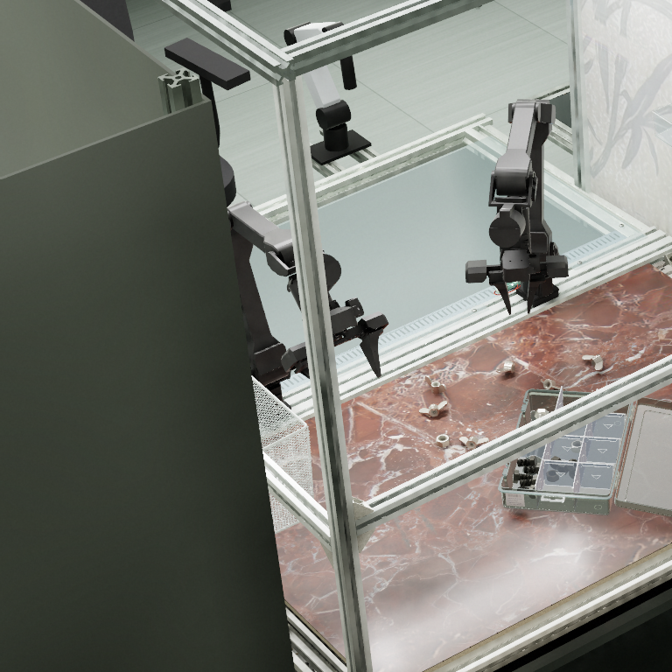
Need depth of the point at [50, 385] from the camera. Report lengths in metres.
3.03
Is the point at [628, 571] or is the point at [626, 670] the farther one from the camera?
point at [626, 670]
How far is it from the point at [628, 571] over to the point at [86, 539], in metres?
1.10
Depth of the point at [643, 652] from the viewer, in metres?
4.81
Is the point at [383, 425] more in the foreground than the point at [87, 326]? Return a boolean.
false
